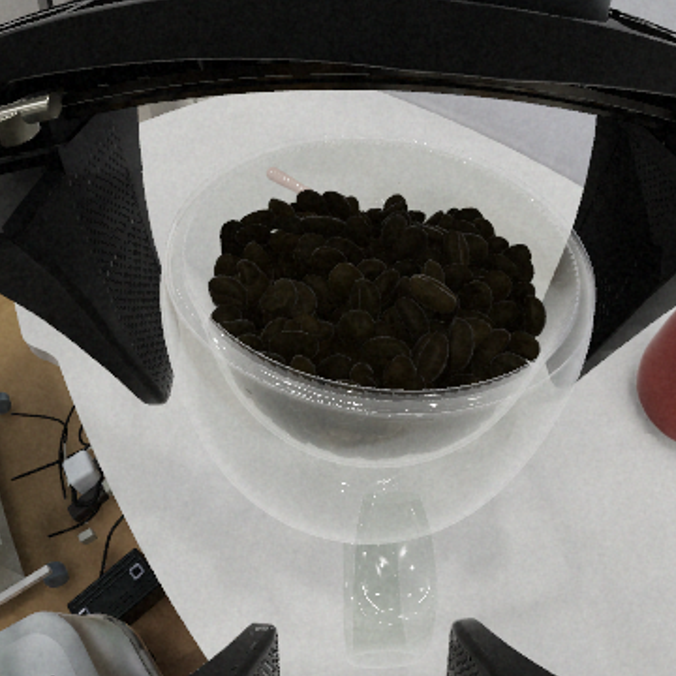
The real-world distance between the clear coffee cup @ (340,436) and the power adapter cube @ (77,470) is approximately 44 inches.
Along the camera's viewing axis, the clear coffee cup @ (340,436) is 3 inches out.
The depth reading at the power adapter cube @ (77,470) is 38 inches.
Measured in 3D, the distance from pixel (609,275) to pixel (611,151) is 1 inch.
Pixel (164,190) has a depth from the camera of 20 inches.
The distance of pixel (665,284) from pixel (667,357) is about 9 inches.
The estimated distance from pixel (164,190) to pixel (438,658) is 20 inches.
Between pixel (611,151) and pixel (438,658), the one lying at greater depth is pixel (438,658).
